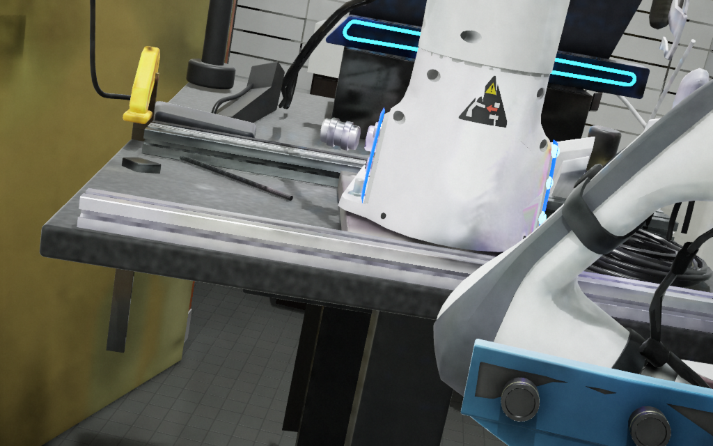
The estimated depth of the point at (x=29, y=256) from the camera is 1535 mm.
The estimated depth of the point at (x=368, y=125) from the camera is 1170 mm.
Depth-wise, of the point at (x=557, y=295) and the point at (x=120, y=260), the nearer is the point at (x=557, y=295).
Measured point to point, the point at (x=501, y=8) and the point at (x=368, y=125) are 525 mm apart.
